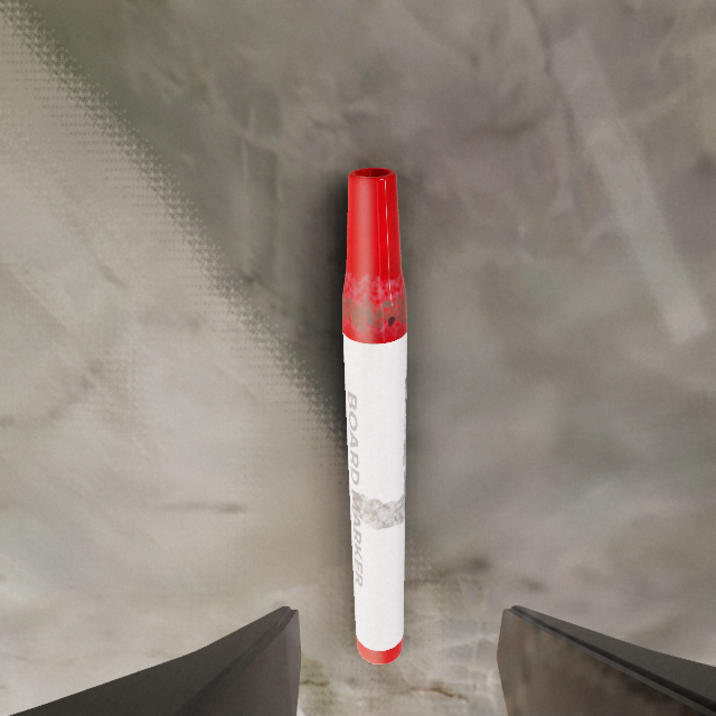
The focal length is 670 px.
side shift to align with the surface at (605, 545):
right 6.2 cm
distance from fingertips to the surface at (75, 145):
10.9 cm
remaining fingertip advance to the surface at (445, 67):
6.8 cm
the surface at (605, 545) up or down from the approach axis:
down
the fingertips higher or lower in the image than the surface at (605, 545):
lower
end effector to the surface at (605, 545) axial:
6.8 cm
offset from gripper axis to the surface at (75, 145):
left 6.3 cm and up 5.9 cm
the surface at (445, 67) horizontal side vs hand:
right
